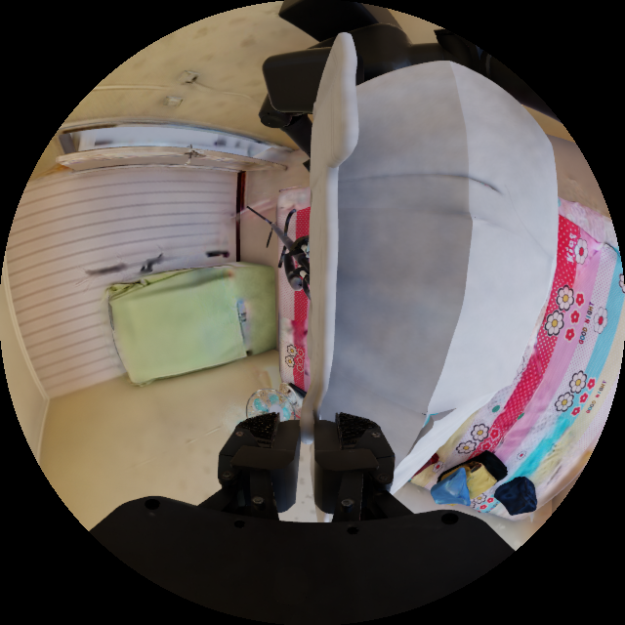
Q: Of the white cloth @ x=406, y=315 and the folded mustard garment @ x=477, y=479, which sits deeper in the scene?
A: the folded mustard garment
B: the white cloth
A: A
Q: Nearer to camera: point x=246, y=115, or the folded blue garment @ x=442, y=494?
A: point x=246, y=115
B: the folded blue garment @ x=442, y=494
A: B
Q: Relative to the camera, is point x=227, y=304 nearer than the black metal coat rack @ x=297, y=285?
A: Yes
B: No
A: B
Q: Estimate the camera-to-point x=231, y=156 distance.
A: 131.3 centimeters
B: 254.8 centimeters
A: A
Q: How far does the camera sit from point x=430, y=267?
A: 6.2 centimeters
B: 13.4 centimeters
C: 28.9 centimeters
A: B
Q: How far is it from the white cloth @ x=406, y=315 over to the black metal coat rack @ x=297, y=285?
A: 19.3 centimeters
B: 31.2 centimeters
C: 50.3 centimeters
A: C
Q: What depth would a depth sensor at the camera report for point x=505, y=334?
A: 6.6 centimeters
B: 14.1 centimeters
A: B
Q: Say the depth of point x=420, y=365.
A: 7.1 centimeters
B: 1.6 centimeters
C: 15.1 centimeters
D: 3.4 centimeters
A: C
